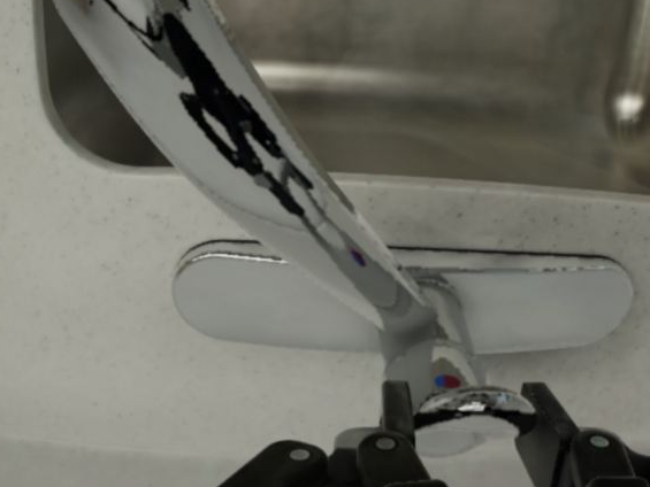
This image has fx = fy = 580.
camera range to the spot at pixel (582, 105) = 39.4 cm.
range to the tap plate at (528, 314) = 29.0 cm.
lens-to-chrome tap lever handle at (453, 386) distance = 20.2 cm.
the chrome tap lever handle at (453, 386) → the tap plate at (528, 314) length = 10.8 cm.
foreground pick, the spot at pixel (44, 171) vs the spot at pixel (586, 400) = The spot at pixel (44, 171).
